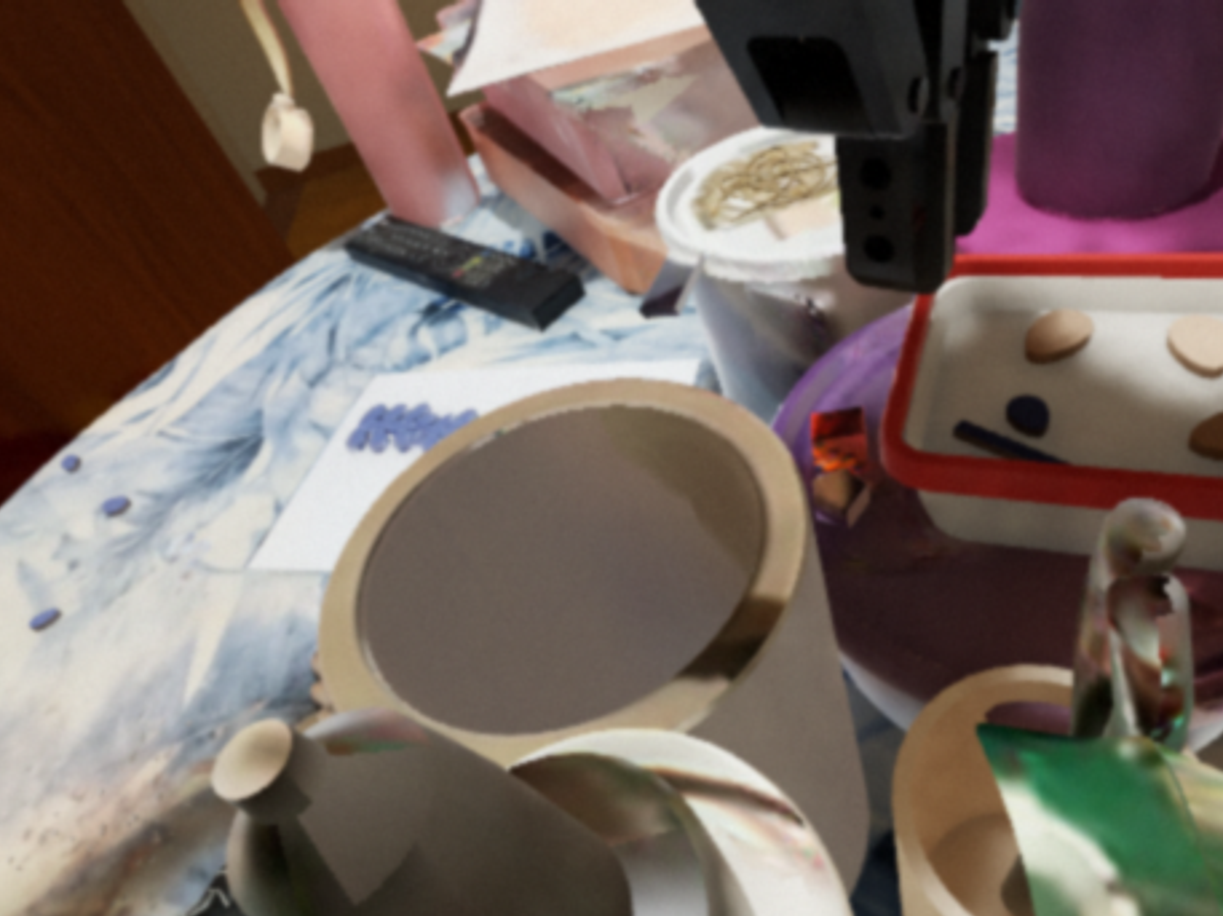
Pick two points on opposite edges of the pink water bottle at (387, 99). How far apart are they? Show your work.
True size ≈ 6.9 cm
Edges: (342, 124), (430, 76)
Apparent size = √((430 - 342)² + (124 - 76)²) = 100 px
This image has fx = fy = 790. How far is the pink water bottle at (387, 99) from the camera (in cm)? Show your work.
Distance = focal length · true size / apparent size = 790 · 6.9 / 100 = 54.5 cm
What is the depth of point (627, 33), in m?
0.404
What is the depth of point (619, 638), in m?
0.250
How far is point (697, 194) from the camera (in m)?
0.346
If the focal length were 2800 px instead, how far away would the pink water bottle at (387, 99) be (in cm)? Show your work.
Distance = focal length · true size / apparent size = 2800 · 6.9 / 100 = 193.2 cm
